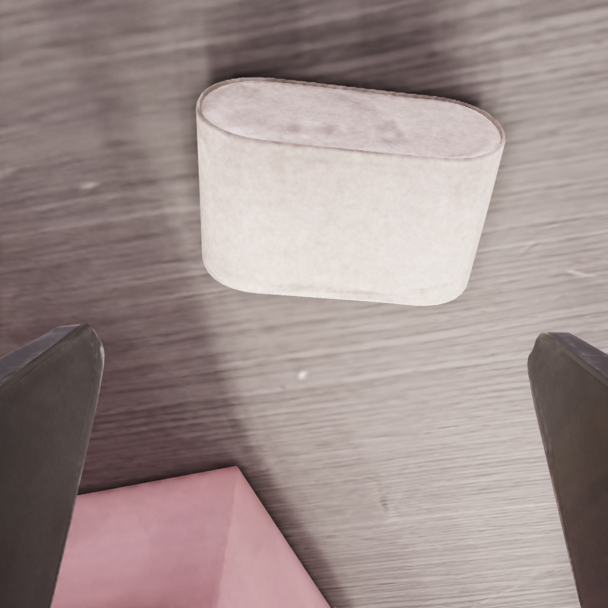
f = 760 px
Tell me if the small white watch cushion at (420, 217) is further right than the fingers. Yes or no?
Yes.

What's the approach distance from the fingertips to the small white watch cushion? A rough figure will do. Write numbers in words.
Four centimetres.

Which way, and how far, should the hand shift sideways to be centered on point (235, 356)? A rough figure will do. Write numbers in words.
Three centimetres to the left.

How far to the left or right of where the gripper is pointing is point (118, 535)? A rough figure will do. Write numbers in words.
Eight centimetres to the left.

Estimate depth: point (235, 356). A rough figure will do. Write numbers in words.
Twenty-five centimetres.

Find: distance between gripper tips and point (331, 487). A rough figure will do. Write numbers in words.
Seventeen centimetres.

